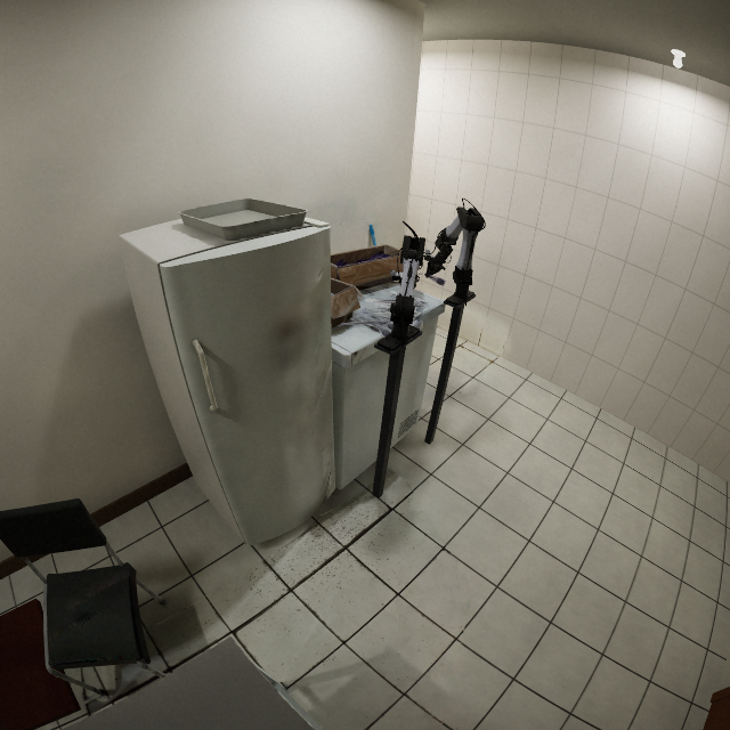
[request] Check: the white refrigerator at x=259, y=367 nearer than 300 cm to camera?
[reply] yep
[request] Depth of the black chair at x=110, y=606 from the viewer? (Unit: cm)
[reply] 89.5 cm
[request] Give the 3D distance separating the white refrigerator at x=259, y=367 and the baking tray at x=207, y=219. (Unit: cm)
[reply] 60.3 cm
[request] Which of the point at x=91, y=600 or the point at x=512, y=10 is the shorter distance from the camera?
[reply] the point at x=91, y=600
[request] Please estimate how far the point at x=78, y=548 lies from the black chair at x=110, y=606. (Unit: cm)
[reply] 23.4 cm
